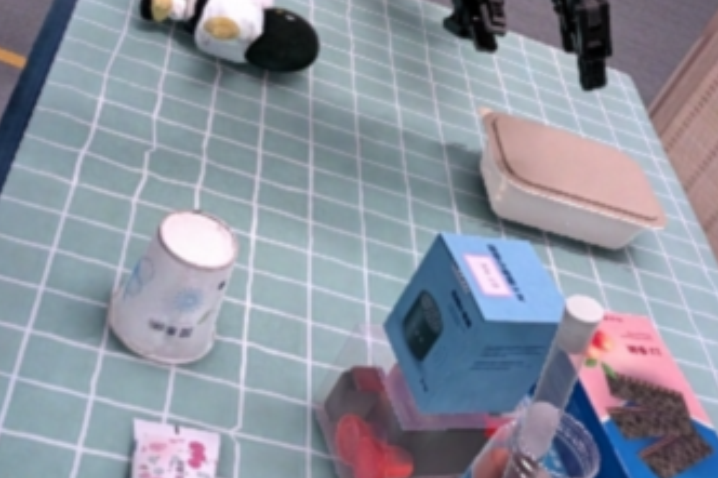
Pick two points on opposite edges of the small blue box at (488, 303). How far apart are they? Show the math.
Actual size ≈ 12.7 cm
Edges: (421, 414), (527, 241)
Size in pixels = √((527 − 421)² + (414 − 241)²) = 203 px
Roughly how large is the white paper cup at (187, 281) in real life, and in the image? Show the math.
Actual size ≈ 10.2 cm
Edges: (139, 354), (226, 223)
Size in pixels = √((226 − 139)² + (354 − 223)²) = 157 px
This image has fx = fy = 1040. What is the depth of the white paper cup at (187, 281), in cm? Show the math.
Distance = focal length × actual size / size in pixels = 1040 × 10.2 / 157 = 67.6 cm
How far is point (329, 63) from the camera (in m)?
1.094
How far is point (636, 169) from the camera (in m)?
1.048
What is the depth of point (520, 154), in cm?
97.8
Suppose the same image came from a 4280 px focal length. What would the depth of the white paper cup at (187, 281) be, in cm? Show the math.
Distance = focal length × actual size / size in pixels = 4280 × 10.2 / 157 = 278.1 cm
